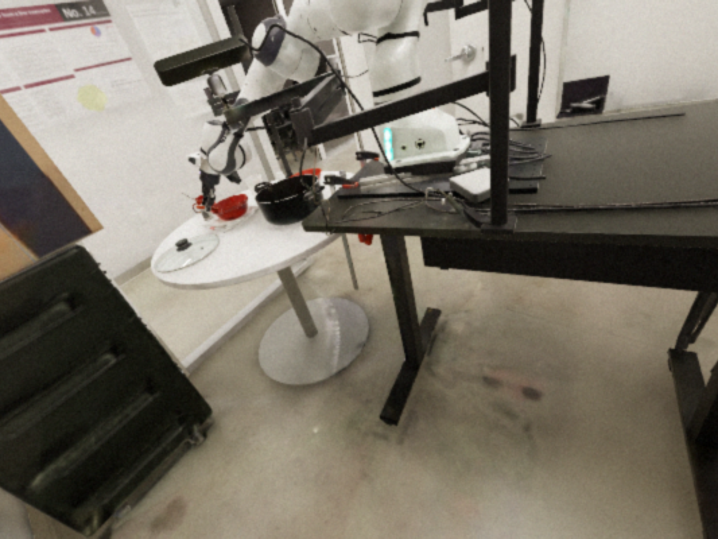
Prompt: Estimate the distance from the camera to the black slatted container at [18, 368].
A. 81.9 cm
B. 44.2 cm
C. 23.8 cm
Response: A.

Prompt: For the glass pot lid at [182, 259] and the flat white box at [478, 192], whose distance to the camera is larger?
A. the flat white box
B. the glass pot lid
Response: B.

Prompt: I want to know how far the point at [462, 353] is from the camera.
A. 98.1 cm
B. 142.1 cm
Response: B.

Prompt: which of the point at [426, 289] and the point at [282, 512] does the camera see from farther away
A. the point at [282, 512]
B. the point at [426, 289]
Response: B.

Prompt: What's the z-distance of the point at [602, 511] from the camera?
A. 159.5 cm
B. 91.5 cm
Response: B.

